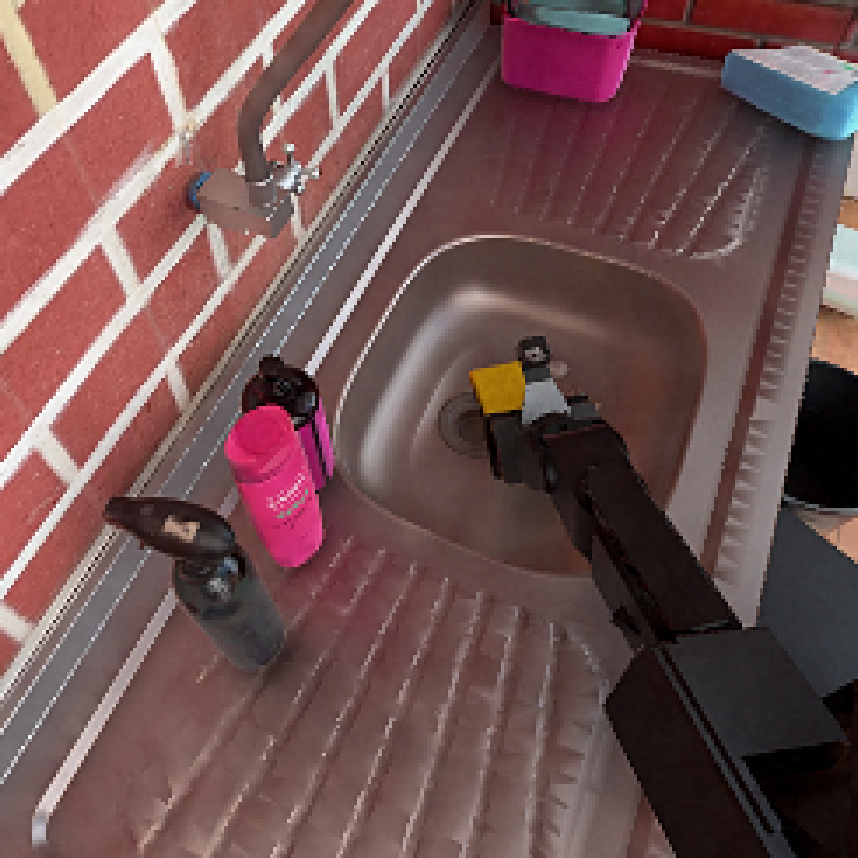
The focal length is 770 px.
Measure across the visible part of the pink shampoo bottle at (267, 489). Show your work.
True size ≈ 6.0 cm
Opposite edges: (241, 498), (310, 475)
Size in the image = √((310 - 241)² + (498 - 475)²) = 73 px
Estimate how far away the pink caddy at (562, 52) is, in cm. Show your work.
True size ≈ 16.5 cm
Opposite edges: (501, 51), (630, 54)
Size in the image = √((630 - 501)² + (54 - 51)²) = 129 px
Depth = focal length × true size / size in the image = 770 × 16.5 / 129 = 98.5 cm
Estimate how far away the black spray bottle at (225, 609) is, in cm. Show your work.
True size ≈ 6.0 cm
Opposite edges: (196, 626), (265, 588)
Size in the image = √((265 - 196)² + (626 - 588)²) = 79 px
Depth = focal length × true size / size in the image = 770 × 6.0 / 79 = 58.5 cm
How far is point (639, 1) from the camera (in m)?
0.96
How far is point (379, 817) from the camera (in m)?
0.60
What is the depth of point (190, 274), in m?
0.69
